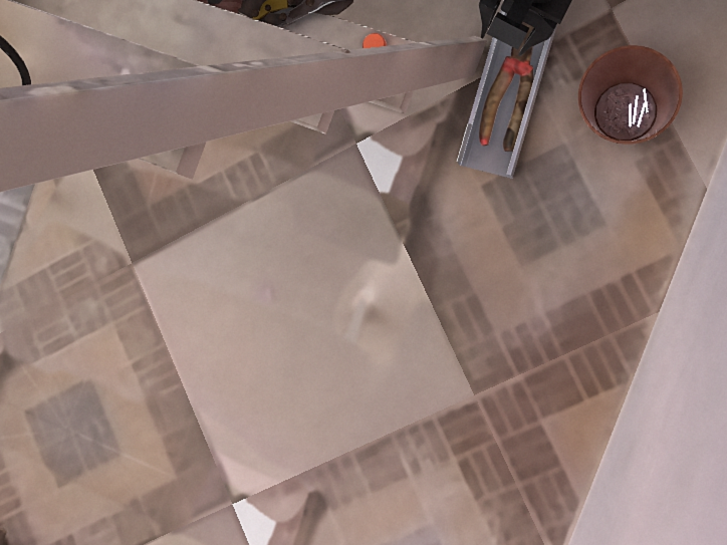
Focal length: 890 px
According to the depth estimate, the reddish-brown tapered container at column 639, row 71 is 46.8 inches from the camera.
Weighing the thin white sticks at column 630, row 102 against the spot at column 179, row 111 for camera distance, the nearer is the spot at column 179, row 111.
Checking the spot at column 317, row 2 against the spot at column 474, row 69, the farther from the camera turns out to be the spot at column 474, row 69.
